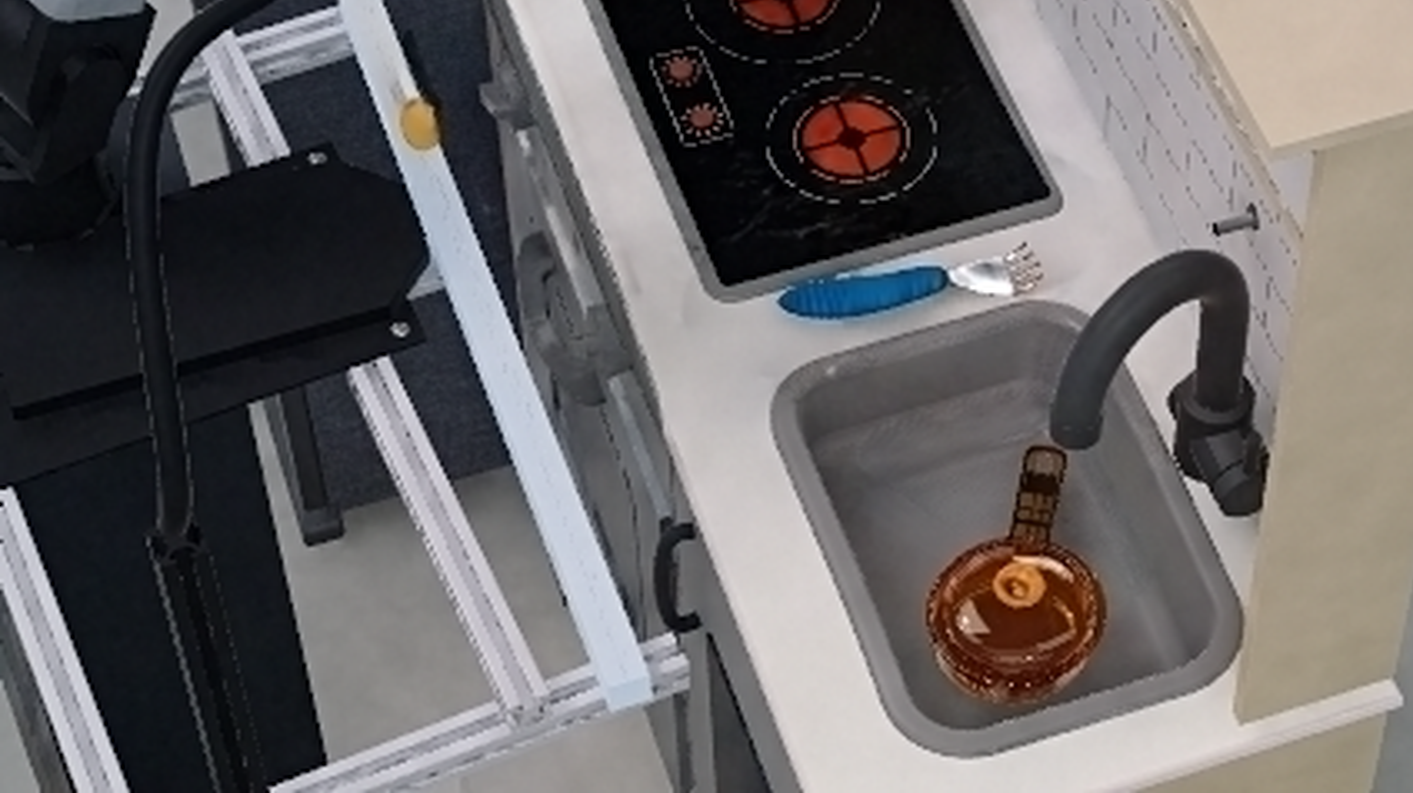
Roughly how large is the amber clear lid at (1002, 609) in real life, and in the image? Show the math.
Physical size ≈ 8.6 cm
Edge pixels: (930, 609), (1105, 609)
Size in pixels = 1105 − 930 = 175 px
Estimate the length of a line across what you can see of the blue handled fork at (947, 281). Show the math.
Physical size ≈ 13.3 cm
Edge pixels: (786, 310), (1039, 266)
Size in pixels = √((1039 − 786)² + (310 − 266)²) = 257 px
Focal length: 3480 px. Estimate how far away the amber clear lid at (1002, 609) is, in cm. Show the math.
Distance from the camera = focal length × physical size ÷ size in pixels = 3480 × 8.6 ÷ 175 = 171.0 cm
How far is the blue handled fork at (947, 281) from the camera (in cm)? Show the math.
Distance from the camera = focal length × physical size ÷ size in pixels = 3480 × 13.3 ÷ 257 = 180.1 cm
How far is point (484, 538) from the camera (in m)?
2.497
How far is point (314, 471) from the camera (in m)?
2.457
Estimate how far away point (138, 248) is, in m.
1.297
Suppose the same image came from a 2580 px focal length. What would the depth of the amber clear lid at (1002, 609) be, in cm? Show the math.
Distance from the camera = focal length × physical size ÷ size in pixels = 2580 × 8.6 ÷ 175 = 126.8 cm
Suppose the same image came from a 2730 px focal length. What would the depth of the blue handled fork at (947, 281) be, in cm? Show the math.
Distance from the camera = focal length × physical size ÷ size in pixels = 2730 × 13.3 ÷ 257 = 141.3 cm
